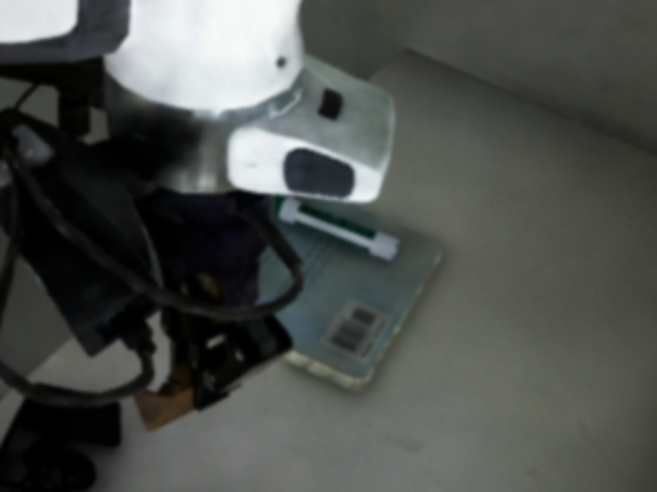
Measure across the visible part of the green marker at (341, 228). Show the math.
True size ≈ 9.5 cm
Edge pixels: (281, 206), (397, 250)
Apparent size = √((397 − 281)² + (250 − 206)²) = 124 px
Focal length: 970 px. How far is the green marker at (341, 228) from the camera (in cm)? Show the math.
Distance from the camera = focal length × true size ÷ apparent size = 970 × 9.5 ÷ 124 = 74.3 cm
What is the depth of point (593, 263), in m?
0.796
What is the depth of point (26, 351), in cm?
175.8
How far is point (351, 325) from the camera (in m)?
0.691
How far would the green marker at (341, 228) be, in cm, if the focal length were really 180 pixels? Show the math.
Distance from the camera = focal length × true size ÷ apparent size = 180 × 9.5 ÷ 124 = 13.8 cm
